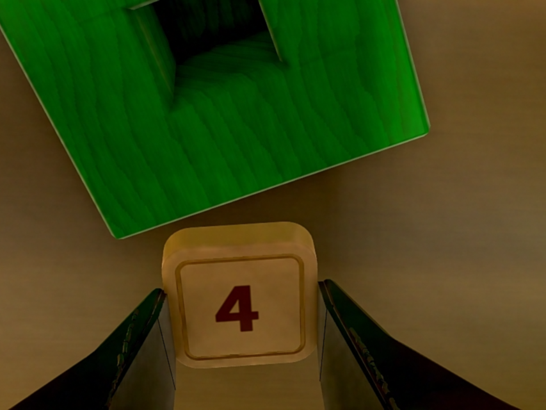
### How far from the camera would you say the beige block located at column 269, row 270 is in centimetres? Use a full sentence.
From the viewpoint of this photo, the beige block located at column 269, row 270 is 14.1 cm away.

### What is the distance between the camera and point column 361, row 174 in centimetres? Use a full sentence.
The camera sees point column 361, row 174 at a depth of 21.7 cm.

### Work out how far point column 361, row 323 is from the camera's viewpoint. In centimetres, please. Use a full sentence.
The distance between the lens and point column 361, row 323 is 11.7 cm.

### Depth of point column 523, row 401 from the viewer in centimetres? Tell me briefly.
The camera depth at point column 523, row 401 is 26.6 cm.

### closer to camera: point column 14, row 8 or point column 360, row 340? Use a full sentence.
Of point column 14, row 8 and point column 360, row 340, the camera is closer to point column 360, row 340.

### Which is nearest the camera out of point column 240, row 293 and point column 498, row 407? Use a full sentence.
Between point column 240, row 293 and point column 498, row 407, the lens is nearest to point column 498, row 407.

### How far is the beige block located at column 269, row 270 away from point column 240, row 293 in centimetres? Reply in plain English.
Straight-line distance, the beige block located at column 269, row 270 to point column 240, row 293: 0.7 cm.

